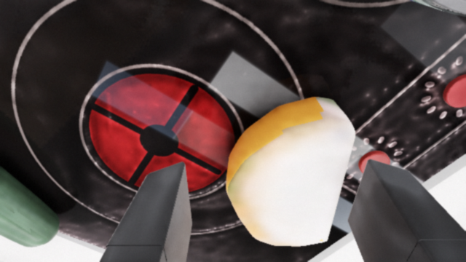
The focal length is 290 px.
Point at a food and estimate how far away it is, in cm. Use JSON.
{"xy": [290, 187], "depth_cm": 9.5}
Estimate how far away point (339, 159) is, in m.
0.088
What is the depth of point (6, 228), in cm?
11.2
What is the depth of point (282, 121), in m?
0.089
